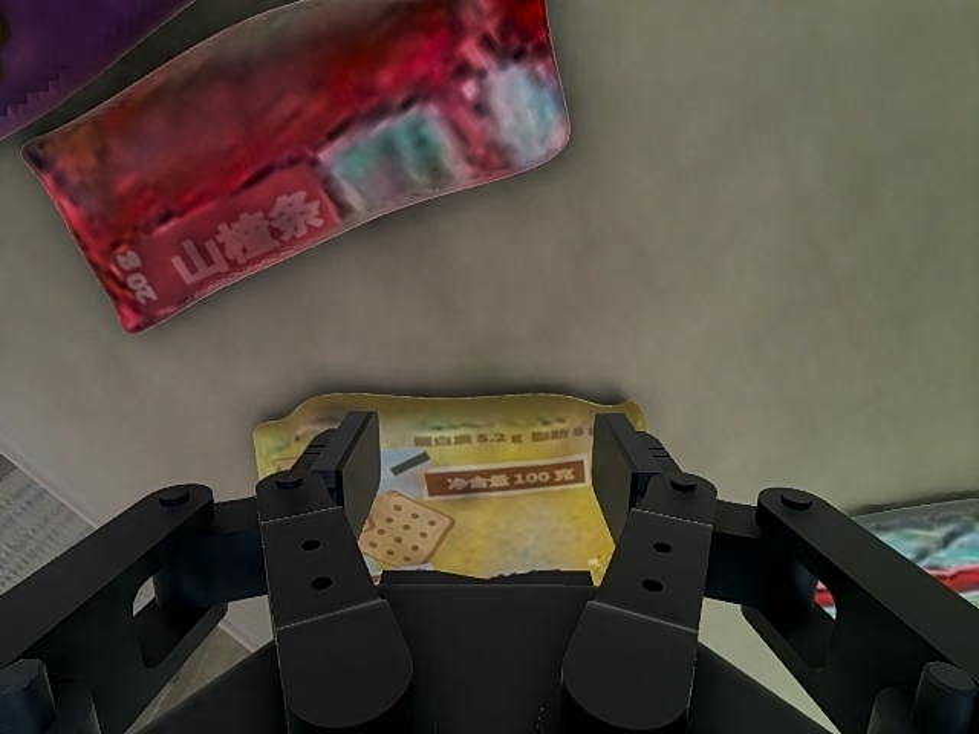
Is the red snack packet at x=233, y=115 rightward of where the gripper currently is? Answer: no
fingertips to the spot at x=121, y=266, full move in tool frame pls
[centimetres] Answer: left 11.7 centimetres, up 4.3 centimetres, forward 4.6 centimetres
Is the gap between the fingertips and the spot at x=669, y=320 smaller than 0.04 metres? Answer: no
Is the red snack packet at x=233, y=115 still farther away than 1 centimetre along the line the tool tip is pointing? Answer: yes
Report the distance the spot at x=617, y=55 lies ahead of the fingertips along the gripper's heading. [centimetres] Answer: 5.0 centimetres
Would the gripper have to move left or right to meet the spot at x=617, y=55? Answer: right
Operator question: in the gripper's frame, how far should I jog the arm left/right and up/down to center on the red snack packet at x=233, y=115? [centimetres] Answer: left 7.1 centimetres, up 8.6 centimetres
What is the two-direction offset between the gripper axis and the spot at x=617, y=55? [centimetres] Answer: right 3.9 centimetres, up 10.4 centimetres
